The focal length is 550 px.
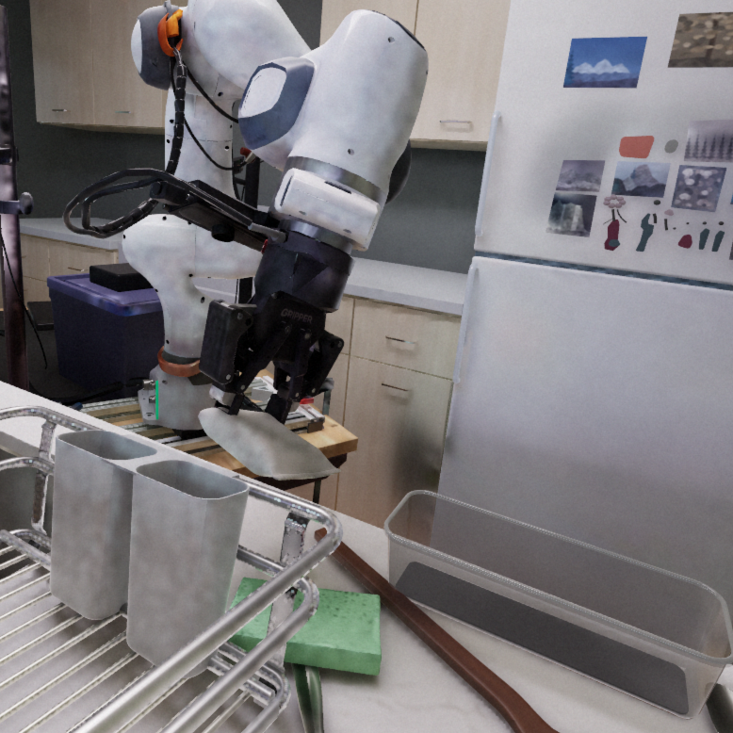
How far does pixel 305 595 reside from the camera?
31.8 cm

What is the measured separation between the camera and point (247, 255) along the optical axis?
3.124 feet

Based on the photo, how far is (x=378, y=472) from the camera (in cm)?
193.5

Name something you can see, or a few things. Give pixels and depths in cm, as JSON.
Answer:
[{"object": "metal spoon", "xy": [304, 680], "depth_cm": 36.2}, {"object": "clear rectangular container", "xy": [512, 576], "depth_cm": 46.3}, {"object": "gray utensil holder", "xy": [159, 503], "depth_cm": 32.5}]

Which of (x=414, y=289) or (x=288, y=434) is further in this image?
(x=414, y=289)

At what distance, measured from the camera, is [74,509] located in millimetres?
367

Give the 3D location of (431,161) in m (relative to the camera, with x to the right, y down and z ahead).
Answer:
(0.261, -0.836, 2.180)

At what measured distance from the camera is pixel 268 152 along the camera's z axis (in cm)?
47.0

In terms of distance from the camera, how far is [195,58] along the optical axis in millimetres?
711

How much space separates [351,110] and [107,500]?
32.1cm

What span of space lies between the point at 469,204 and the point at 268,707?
207.9 centimetres

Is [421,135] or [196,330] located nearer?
[196,330]

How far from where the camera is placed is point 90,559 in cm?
36.2

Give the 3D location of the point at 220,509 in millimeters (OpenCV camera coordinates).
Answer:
(-84, 82, 318)

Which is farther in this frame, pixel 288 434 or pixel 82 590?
pixel 288 434

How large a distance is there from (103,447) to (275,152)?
0.284m

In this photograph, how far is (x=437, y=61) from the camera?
1.753 meters

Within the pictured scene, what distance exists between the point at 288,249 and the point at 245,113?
14.9 cm
